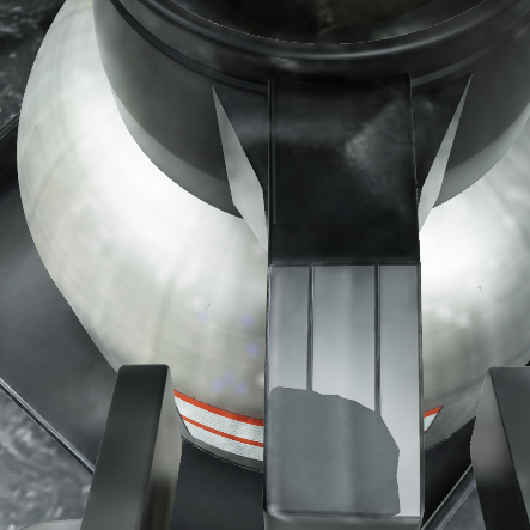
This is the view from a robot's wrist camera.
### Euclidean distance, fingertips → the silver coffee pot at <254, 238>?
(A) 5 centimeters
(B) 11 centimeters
A

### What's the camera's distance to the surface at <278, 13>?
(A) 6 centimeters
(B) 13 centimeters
B

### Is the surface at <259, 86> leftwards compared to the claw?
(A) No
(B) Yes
B

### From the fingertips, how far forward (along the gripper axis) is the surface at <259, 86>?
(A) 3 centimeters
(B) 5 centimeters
A

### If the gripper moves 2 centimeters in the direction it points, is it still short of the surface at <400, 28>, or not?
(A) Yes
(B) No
A

